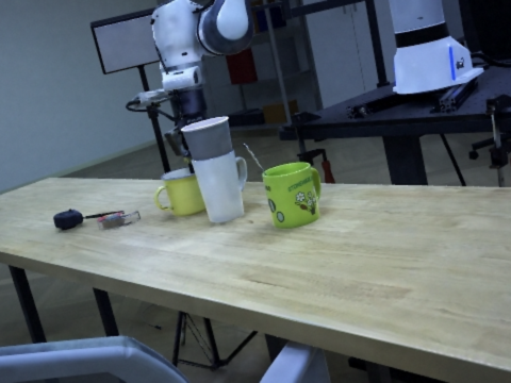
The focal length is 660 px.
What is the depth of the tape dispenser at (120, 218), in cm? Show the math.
Actual size ≈ 9.0 cm
Endpoints: (98, 223), (139, 215)
Size in the image = sqrt((139 - 98)^2 + (223 - 215)^2) = 42 px
Distance from the camera = focal length * actual size / size in the image = 660 * 9.0 / 42 = 141.4 cm
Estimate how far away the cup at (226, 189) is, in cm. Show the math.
Actual size ≈ 12.6 cm
Endpoints: (217, 157), (235, 219)
Size in the image = sqrt((235 - 217)^2 + (219 - 157)^2) = 65 px
Distance from the camera = focal length * actual size / size in the image = 660 * 12.6 / 65 = 127.9 cm
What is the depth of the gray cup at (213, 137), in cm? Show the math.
Actual size ≈ 8.2 cm
Endpoints: (187, 145), (229, 133)
Size in the image = sqrt((229 - 187)^2 + (145 - 133)^2) = 44 px
Distance from the camera = focal length * actual size / size in the image = 660 * 8.2 / 44 = 123.0 cm
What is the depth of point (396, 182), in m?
1.559
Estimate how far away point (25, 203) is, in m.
1.941
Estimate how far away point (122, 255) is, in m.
1.202
